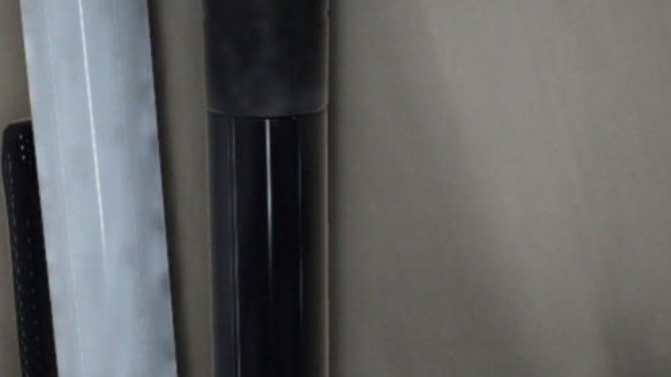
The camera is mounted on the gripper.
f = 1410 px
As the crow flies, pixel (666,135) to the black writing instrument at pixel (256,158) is 3.9cm.
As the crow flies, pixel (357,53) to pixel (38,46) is 2.9cm.
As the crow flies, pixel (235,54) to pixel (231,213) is 1.4cm.
